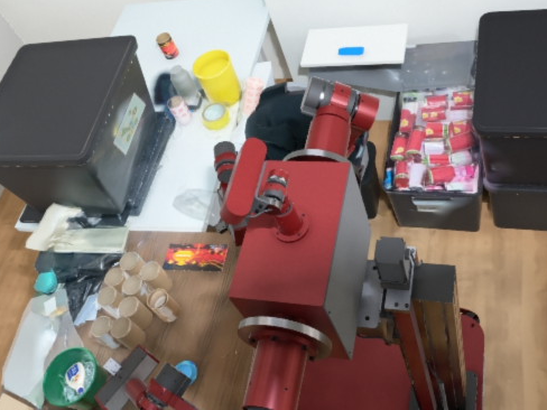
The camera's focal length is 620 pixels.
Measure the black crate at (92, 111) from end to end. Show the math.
Physical size ~ 65.1 cm
Opposite edges: (28, 204), (124, 35)
Size in pixels = sqrt((124 - 28)**2 + (204 - 35)**2) = 194 px
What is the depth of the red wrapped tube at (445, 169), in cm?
230.3
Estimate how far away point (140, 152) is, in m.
2.170
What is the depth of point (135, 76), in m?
2.068
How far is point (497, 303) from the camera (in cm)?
233.8
